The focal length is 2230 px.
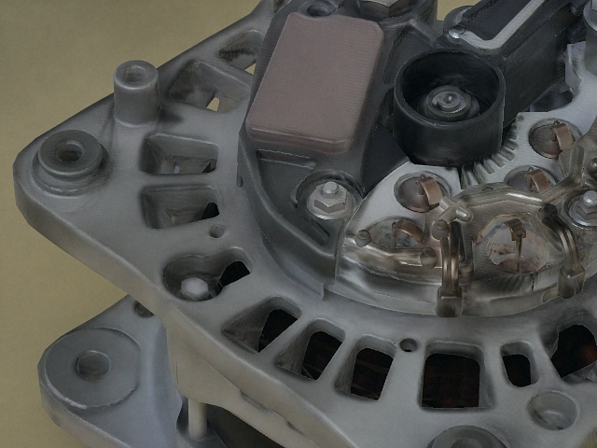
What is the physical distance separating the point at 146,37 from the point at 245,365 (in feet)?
0.918

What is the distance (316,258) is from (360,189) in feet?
0.074

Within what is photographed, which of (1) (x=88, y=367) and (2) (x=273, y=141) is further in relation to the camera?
(1) (x=88, y=367)

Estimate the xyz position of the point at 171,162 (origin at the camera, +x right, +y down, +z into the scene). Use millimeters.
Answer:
(-32, -15, 553)

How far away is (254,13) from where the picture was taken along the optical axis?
1.898 ft

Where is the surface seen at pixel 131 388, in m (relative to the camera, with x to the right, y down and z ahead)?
(-0.044, 0.044, 0.592)

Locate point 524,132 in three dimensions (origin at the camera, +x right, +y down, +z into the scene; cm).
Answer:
(5.3, -2.2, 52.5)

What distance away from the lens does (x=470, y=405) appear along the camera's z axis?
20.41 inches

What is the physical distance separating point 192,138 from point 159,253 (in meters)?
0.038

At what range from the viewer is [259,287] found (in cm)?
51.7

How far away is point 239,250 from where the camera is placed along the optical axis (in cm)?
52.5

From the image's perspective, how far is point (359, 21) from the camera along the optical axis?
54.1 centimetres

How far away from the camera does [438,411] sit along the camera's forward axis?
49.1 centimetres

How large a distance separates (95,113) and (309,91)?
0.196 feet

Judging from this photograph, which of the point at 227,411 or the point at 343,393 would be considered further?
the point at 227,411

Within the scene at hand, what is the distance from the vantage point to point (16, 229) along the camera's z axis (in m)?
0.700

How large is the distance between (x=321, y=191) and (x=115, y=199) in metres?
0.056

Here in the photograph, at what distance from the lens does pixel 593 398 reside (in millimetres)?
494

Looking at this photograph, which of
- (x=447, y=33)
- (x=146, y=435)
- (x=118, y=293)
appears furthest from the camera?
(x=118, y=293)

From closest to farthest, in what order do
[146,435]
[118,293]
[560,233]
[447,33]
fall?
1. [560,233]
2. [447,33]
3. [146,435]
4. [118,293]

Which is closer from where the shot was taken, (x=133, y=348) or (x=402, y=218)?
(x=402, y=218)

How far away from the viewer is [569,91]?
543mm

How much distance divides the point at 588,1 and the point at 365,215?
78mm
